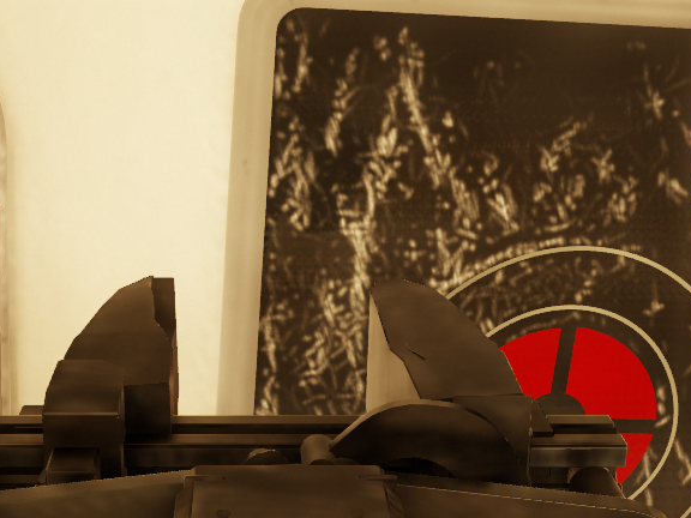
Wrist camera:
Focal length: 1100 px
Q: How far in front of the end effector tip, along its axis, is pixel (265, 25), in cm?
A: 4.7 centimetres
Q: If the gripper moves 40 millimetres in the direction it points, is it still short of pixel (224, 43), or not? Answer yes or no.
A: yes
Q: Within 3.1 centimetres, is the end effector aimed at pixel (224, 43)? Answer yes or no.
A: no
